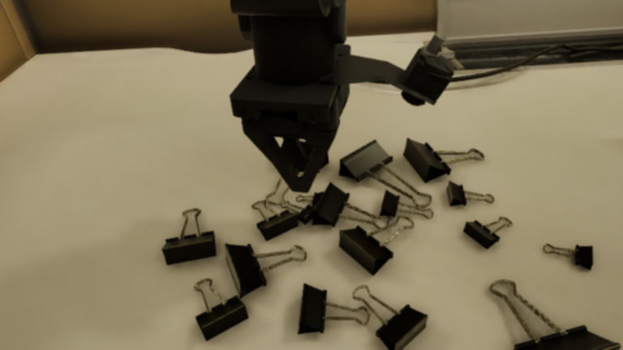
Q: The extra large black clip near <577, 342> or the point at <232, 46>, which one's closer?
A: the extra large black clip near <577, 342>
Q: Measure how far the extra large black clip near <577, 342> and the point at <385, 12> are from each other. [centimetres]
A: 62.5 centimeters
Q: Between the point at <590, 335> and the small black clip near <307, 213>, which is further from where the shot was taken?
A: the small black clip near <307, 213>
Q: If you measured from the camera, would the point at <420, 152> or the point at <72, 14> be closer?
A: the point at <420, 152>
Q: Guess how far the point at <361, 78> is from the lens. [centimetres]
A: 27.5 centimeters
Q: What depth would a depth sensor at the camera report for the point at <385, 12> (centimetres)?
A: 74.6 centimeters
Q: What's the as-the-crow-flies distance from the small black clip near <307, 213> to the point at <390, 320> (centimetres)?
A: 12.5 centimeters
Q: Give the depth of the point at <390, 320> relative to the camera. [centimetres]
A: 28.4 centimeters
